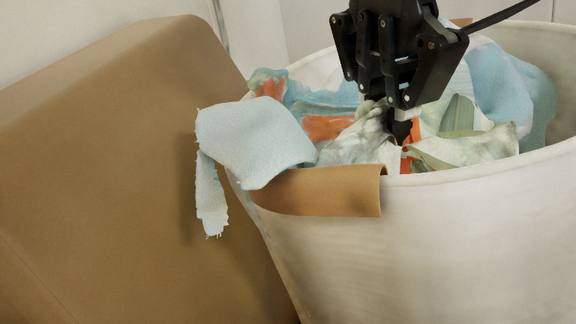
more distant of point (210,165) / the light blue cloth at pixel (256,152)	point (210,165)
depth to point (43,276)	14 inches
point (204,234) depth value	21 inches
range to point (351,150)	14 inches
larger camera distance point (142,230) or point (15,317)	point (142,230)
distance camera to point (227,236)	22 inches
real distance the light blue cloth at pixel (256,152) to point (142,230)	6 inches
